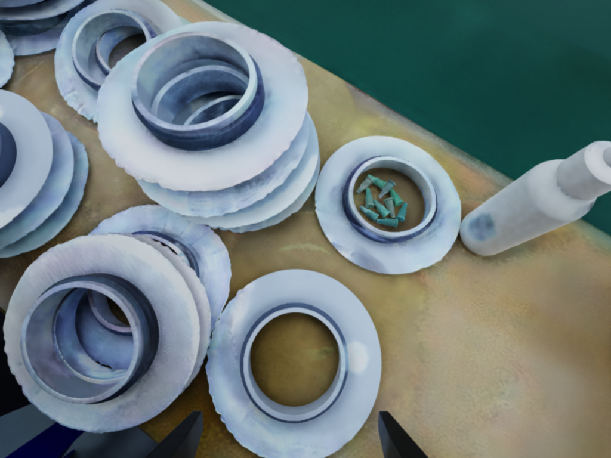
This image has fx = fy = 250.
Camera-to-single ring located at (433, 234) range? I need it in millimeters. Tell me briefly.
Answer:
Roughly 187 mm.
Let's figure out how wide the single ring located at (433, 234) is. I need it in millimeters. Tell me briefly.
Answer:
Around 112 mm across.
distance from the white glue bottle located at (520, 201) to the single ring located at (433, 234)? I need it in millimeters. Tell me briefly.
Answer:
Close to 57 mm.
